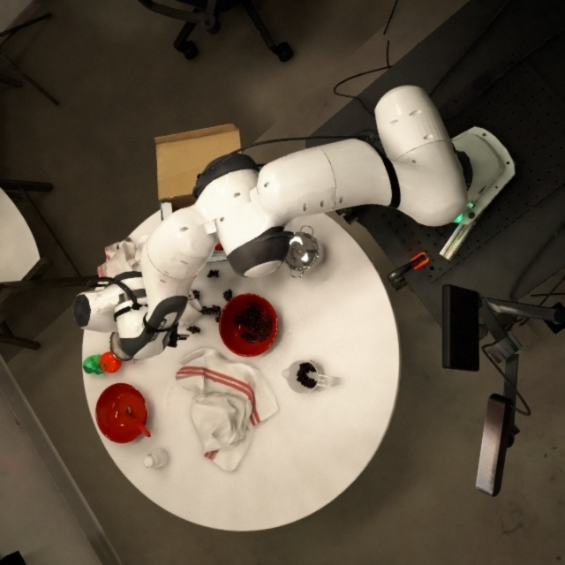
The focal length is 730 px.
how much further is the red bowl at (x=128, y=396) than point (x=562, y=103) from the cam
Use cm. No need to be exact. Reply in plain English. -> by 47 cm
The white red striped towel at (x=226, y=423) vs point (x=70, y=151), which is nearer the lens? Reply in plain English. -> The white red striped towel at (x=226, y=423) sits closer.
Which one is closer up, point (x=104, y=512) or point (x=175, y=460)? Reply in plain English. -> Point (x=175, y=460) is nearer the lens.
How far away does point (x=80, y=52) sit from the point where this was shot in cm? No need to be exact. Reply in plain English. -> The camera is 303 cm from point (x=80, y=52).
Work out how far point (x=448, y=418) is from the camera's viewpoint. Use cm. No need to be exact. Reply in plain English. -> Roughly 244 cm from the viewpoint.
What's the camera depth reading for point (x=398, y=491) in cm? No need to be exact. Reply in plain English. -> 248 cm or so.
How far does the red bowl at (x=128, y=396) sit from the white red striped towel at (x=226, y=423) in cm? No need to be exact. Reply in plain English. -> Approximately 33 cm.
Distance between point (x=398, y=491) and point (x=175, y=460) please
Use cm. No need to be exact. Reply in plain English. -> Estimated: 89 cm.
